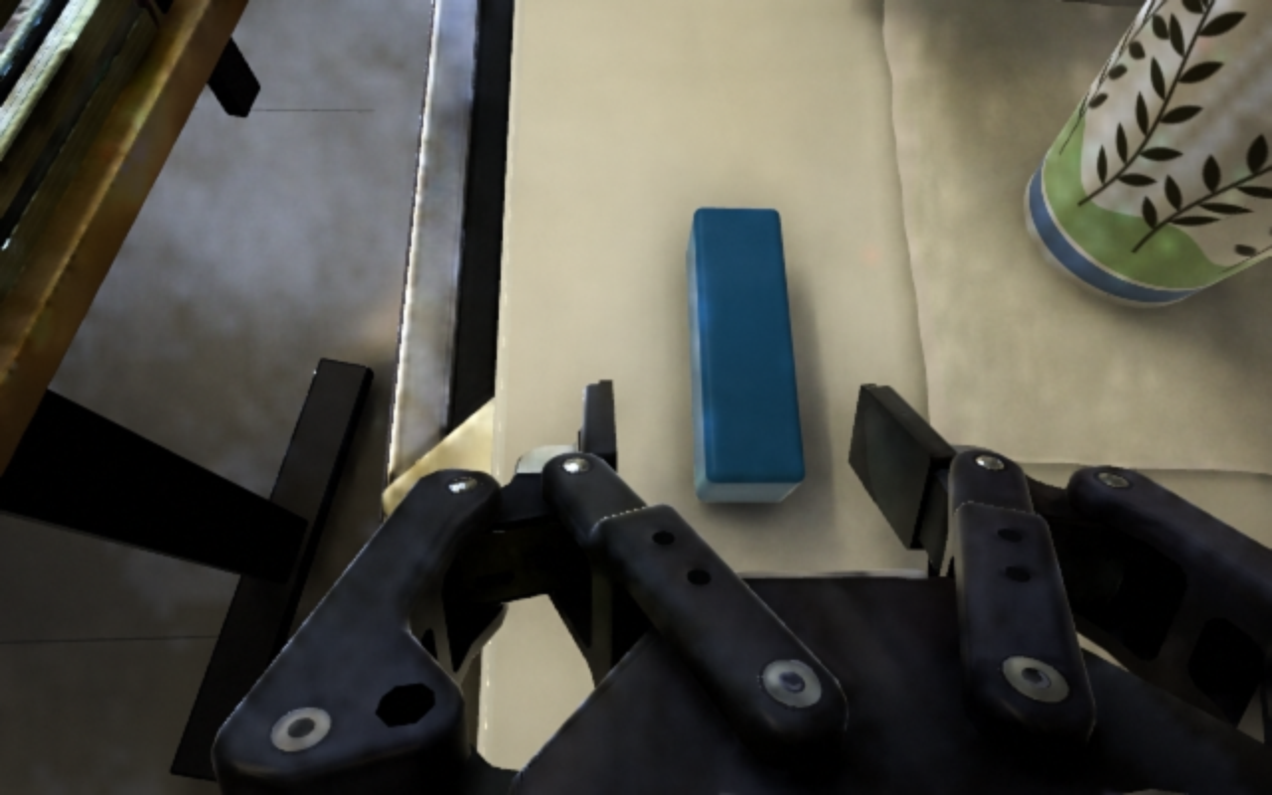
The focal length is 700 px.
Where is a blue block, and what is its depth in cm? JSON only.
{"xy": [742, 456], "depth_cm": 16.6}
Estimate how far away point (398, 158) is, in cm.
127.1
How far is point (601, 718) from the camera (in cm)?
7.5
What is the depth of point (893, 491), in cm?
14.7
